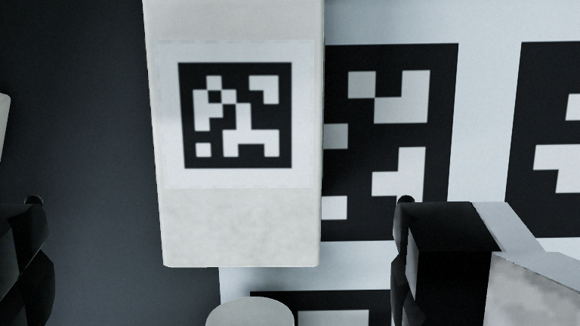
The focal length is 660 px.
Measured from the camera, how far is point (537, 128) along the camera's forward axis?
14.6 centimetres

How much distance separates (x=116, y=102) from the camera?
0.144 metres

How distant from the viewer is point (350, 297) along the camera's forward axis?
0.161 meters

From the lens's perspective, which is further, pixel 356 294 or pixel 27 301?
pixel 356 294

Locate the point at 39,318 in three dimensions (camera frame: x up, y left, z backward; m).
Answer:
(-0.021, 0.034, -0.090)

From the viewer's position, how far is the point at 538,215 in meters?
0.153

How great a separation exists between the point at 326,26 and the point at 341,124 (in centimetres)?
2.2

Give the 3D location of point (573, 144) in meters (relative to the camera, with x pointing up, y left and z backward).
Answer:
(0.004, -0.064, -0.147)

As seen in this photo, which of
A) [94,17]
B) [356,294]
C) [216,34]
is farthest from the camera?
[356,294]

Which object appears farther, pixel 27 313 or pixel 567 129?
pixel 567 129

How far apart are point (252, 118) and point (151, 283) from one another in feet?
0.214

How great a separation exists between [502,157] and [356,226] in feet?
0.121

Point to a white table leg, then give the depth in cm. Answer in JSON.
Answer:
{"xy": [223, 96], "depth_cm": 11.3}

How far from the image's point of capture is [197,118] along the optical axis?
4.49 inches

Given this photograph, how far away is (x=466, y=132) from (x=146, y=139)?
7.2cm

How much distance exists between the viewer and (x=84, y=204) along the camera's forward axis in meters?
0.153

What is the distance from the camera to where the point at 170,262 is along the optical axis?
12.4cm

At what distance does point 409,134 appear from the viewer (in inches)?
5.76
